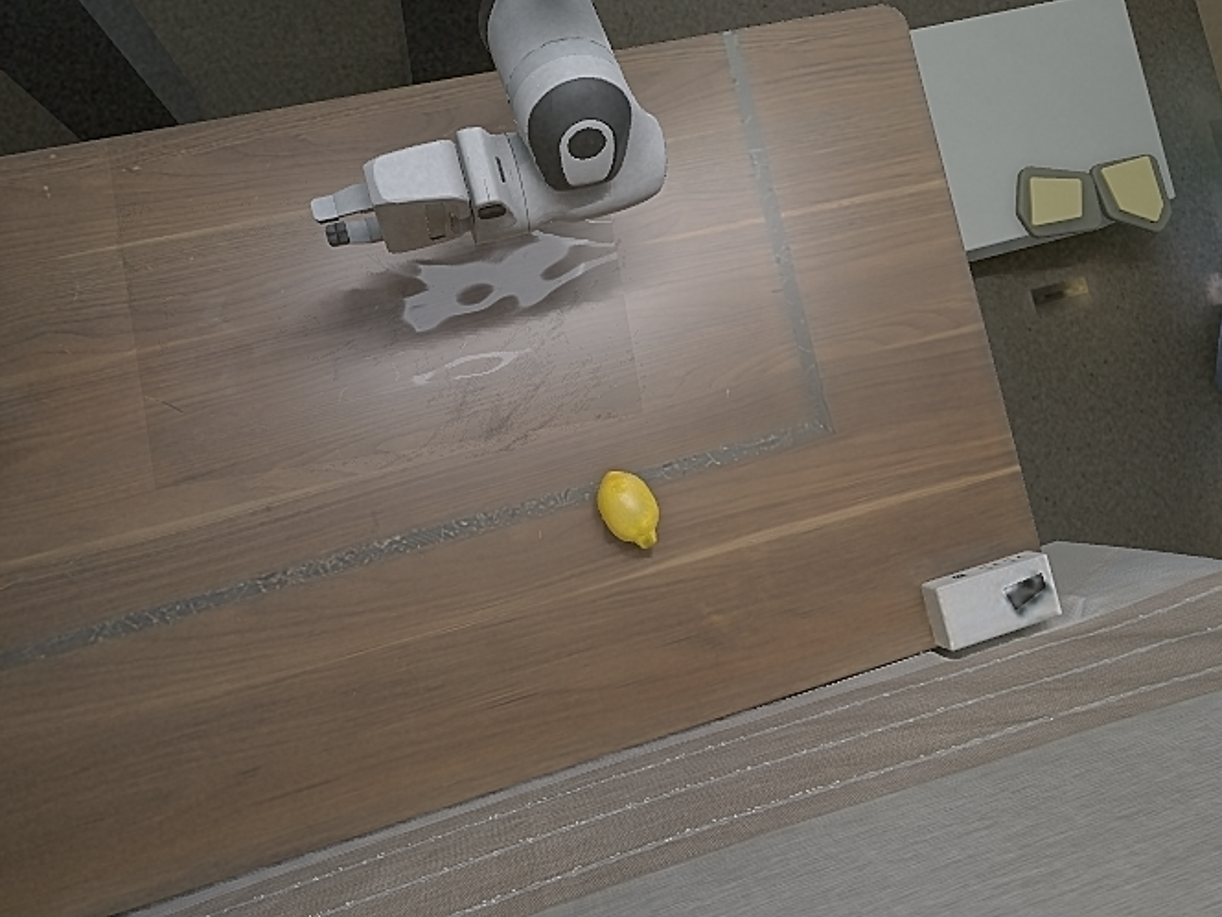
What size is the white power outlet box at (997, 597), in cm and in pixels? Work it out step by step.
Physical size ≈ 14.3 cm
Opposite edges: (929, 619), (1052, 580)
Size in pixels = sqrt((1052 - 929)^2 + (619 - 580)^2) = 129 px
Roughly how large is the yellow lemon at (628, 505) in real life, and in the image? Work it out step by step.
Physical size ≈ 6.9 cm
Opposite edges: (628, 473), (628, 540)
Size in pixels = 540 - 473 = 67 px
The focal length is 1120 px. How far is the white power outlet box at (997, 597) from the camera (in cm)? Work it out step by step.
Depth = focal length * physical size / size in pixels = 1120 * 14.3 / 129 = 124.2 cm
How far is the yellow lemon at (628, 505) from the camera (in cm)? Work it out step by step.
Depth = focal length * physical size / size in pixels = 1120 * 6.9 / 67 = 115.3 cm
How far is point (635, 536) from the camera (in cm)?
115.4
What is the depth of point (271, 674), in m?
1.116
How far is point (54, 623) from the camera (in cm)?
108.0
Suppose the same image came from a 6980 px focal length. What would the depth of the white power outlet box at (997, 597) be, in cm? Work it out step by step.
Depth = focal length * physical size / size in pixels = 6980 * 14.3 / 129 = 773.8 cm
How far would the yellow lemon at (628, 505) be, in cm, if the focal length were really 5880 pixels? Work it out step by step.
Depth = focal length * physical size / size in pixels = 5880 * 6.9 / 67 = 605.6 cm
